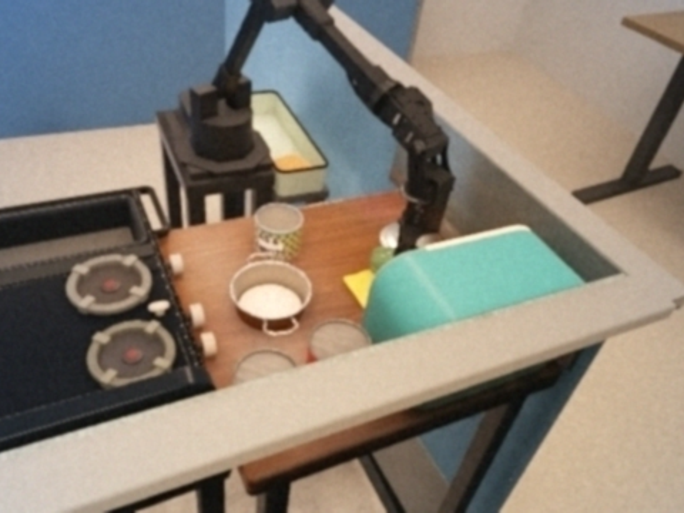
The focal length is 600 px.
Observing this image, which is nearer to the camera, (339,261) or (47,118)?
(339,261)

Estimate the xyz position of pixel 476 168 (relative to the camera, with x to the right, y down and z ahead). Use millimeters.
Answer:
(180, -117, 796)

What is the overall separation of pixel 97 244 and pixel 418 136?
18.78 inches

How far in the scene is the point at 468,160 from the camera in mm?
808

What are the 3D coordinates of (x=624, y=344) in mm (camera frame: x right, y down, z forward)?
(834, 258, 1763)

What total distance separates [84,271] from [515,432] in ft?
2.04

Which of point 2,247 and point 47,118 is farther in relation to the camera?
point 47,118

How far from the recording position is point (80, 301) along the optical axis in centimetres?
67.4

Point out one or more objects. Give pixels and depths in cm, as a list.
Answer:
- pot (284,297): 76.2 cm

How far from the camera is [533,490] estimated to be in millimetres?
1369

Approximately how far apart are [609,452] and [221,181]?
116.2 cm

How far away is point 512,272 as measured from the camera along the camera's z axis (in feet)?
2.05

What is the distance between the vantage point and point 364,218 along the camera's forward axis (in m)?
0.91

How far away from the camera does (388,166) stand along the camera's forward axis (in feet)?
3.31

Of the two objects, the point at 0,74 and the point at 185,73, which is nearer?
the point at 0,74

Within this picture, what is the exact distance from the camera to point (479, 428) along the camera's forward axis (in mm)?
835

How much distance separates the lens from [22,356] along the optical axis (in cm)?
61.8

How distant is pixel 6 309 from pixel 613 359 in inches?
61.97
